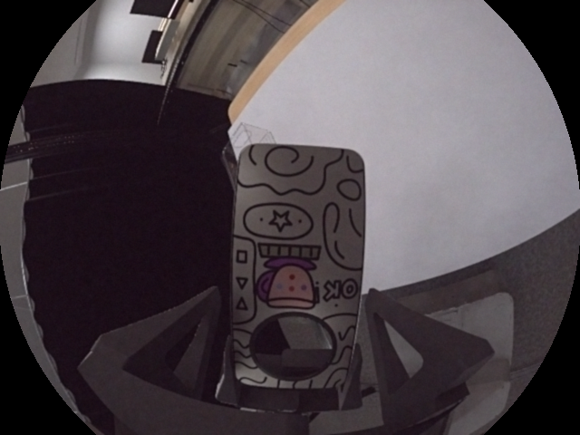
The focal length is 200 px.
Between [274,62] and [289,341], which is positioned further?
[289,341]

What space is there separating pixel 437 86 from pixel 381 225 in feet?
0.713

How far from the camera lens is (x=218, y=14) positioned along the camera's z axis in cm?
76.8

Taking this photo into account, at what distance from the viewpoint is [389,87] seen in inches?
8.74

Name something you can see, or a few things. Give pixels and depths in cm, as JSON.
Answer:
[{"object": "rounded rectangular slab", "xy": [279, 195], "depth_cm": 11.4}]

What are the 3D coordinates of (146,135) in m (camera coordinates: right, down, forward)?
(-0.893, -0.510, 0.951)

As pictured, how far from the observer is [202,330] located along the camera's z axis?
0.091 m

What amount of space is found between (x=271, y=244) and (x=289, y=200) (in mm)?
27

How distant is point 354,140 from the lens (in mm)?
279

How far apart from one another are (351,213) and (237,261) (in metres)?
0.071

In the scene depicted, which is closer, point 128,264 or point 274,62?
point 274,62

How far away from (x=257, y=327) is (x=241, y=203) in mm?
75

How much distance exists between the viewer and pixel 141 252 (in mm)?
978

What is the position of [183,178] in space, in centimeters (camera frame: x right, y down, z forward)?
(-79.8, -28.9, 134.0)

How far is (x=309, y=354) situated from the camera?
16.4cm

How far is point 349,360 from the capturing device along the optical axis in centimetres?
10.5

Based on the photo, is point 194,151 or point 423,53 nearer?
point 423,53

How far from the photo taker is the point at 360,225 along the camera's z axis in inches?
4.44
